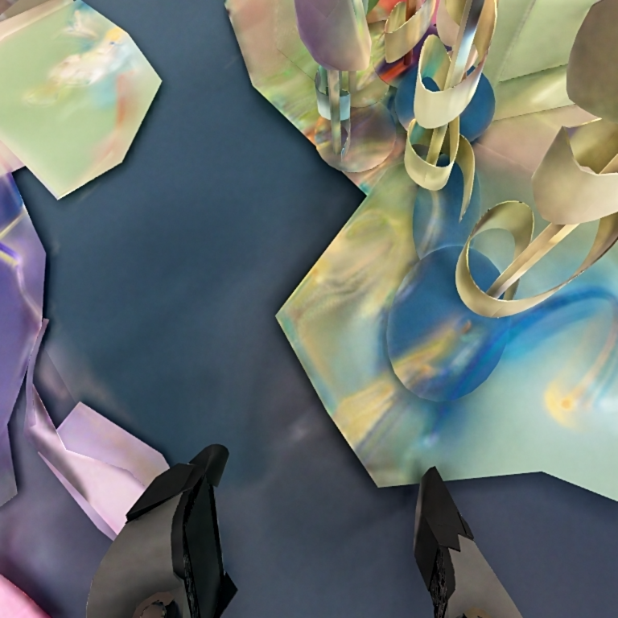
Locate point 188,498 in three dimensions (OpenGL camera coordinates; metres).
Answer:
(-0.033, -0.052, -0.079)

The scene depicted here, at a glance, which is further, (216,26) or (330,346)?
(216,26)

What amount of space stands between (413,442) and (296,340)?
67 mm

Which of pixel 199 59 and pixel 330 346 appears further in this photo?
pixel 199 59

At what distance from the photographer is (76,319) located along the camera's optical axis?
168mm

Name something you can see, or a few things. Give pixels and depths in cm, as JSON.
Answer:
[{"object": "lilac paper sheet", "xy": [74, 451], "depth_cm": 14.9}]

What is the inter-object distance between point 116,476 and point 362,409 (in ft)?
0.419

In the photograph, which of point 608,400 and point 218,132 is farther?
point 218,132

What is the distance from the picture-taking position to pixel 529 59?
0.147 meters

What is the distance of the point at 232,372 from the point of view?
147 millimetres

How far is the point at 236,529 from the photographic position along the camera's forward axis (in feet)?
0.431

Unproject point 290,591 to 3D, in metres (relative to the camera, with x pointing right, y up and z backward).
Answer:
(-0.008, -0.122, -0.123)

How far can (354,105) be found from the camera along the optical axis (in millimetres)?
158

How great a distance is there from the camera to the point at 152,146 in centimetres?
18.6

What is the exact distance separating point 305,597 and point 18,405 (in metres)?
0.183

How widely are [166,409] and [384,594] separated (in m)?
0.128

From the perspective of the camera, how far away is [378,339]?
13.2 centimetres

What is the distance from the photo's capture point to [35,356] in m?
0.164
